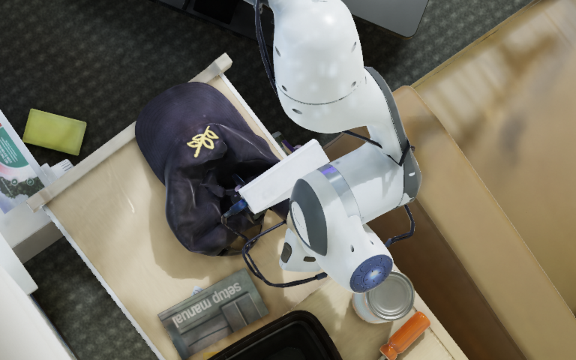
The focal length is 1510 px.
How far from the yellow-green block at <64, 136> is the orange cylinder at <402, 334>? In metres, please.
0.99 m
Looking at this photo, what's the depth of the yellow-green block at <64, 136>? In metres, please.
3.00 m
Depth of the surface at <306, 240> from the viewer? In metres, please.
2.07 m
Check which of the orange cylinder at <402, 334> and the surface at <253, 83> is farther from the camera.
The surface at <253, 83>
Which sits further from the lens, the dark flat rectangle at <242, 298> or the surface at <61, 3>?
The surface at <61, 3>
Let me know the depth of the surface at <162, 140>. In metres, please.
2.30 m
